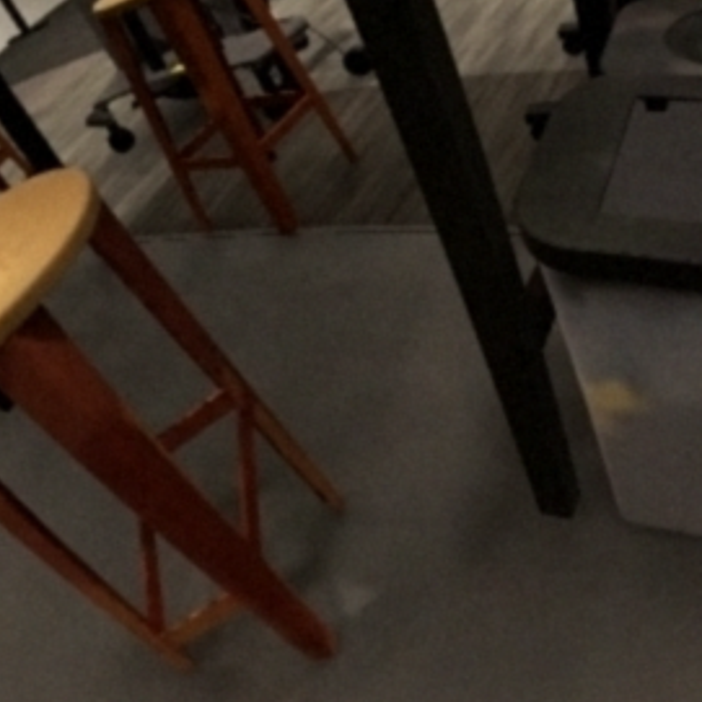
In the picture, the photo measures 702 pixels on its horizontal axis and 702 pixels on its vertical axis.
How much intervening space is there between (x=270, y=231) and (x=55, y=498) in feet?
2.647

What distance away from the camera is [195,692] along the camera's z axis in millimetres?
1077

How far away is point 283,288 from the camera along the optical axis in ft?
5.555

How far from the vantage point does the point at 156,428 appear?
1.541m

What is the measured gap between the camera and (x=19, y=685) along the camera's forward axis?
122.8 centimetres

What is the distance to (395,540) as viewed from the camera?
1129 mm

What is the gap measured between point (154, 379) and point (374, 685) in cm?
91.7

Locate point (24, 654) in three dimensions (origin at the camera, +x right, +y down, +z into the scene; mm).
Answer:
(-628, 535, 1274)

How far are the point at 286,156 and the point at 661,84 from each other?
5.051 feet

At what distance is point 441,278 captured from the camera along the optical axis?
1509 mm

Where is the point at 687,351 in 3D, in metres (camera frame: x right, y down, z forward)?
(0.301, -0.007, 0.647)

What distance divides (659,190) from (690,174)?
46 millimetres

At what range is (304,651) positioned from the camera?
40.06 inches

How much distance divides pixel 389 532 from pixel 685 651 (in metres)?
0.479

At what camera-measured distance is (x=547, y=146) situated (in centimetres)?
70.6

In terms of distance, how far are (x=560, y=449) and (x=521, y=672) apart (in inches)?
11.63

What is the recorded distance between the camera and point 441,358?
1354 millimetres

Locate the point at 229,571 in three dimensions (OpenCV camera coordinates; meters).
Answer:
(-0.147, 0.255, 0.873)
